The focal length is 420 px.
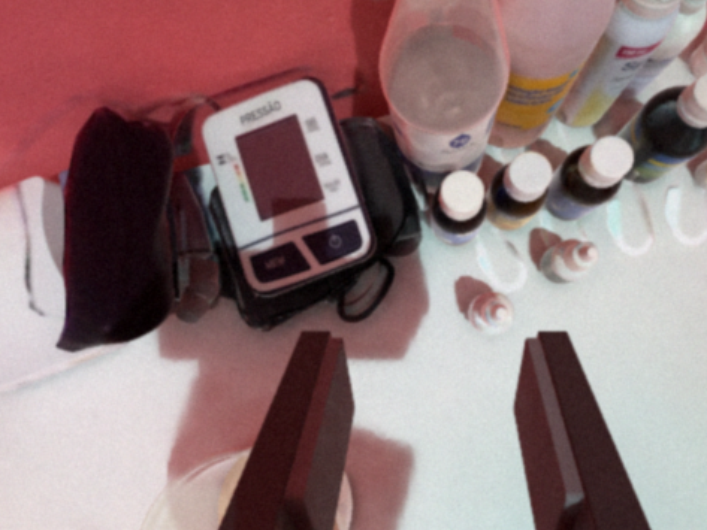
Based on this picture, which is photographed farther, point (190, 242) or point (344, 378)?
point (190, 242)

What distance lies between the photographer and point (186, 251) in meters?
0.33

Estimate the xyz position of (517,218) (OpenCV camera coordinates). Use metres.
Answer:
(0.115, -0.032, 0.274)

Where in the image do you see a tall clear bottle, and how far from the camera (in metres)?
(434,88), 0.187 metres

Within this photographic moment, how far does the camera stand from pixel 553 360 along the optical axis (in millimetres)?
82

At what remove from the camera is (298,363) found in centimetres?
9.2

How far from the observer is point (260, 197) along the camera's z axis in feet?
0.99

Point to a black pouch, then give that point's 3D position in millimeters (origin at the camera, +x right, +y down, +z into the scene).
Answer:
(100, 199), at (-140, -38, 273)

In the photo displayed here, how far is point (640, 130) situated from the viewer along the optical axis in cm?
25.5

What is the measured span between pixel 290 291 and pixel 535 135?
220 millimetres

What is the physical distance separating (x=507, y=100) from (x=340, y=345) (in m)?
0.23

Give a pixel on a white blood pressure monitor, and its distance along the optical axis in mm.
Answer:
(257, 144), 306 mm

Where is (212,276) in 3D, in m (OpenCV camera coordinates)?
(-0.099, 0.009, 0.334)

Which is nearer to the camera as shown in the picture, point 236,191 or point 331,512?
point 331,512

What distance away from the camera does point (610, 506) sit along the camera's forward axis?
0.191ft

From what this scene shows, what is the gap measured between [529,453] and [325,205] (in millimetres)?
227

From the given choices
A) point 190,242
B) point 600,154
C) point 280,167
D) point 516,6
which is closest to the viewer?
point 516,6

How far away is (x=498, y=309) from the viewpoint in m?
0.24

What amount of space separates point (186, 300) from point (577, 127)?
1.067ft

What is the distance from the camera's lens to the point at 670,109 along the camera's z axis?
23.5cm
